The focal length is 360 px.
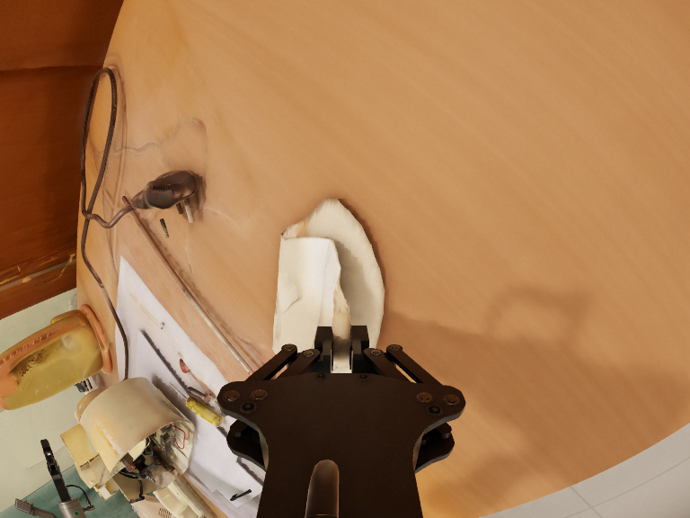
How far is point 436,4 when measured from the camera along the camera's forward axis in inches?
5.61

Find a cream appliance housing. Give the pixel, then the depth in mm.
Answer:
(116, 440), 308 mm

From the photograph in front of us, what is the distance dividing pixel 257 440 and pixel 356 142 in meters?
0.15

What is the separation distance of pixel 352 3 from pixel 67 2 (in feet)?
1.18

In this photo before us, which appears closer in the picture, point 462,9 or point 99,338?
point 462,9

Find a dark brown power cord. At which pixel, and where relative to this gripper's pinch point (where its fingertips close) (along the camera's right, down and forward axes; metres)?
(164, 186), offset (-0.131, -0.094, 0.047)

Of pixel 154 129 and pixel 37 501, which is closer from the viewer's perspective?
pixel 154 129

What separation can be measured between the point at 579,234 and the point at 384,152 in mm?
108

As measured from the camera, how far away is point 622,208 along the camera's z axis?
0.425ft

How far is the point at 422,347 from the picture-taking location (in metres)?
0.21

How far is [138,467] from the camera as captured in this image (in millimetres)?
453

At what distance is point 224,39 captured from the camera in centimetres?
21.1

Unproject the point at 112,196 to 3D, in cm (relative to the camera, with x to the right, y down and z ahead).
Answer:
(-27.4, -7.4, 35.5)

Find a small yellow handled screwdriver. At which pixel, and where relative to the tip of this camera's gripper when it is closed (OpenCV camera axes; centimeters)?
[206, 411], offset (-15.5, 13.1, 16.8)

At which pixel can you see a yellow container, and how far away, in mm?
(59,354), 462 mm

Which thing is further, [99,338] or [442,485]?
[99,338]

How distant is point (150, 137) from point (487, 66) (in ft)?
0.94

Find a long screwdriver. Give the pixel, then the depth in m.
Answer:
(159,255), 0.310 m

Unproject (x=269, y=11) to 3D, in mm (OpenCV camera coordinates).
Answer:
(-49, -159, 188)

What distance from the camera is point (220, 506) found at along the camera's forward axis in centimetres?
51.8

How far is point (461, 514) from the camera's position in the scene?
23.5cm

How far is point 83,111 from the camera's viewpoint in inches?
14.69
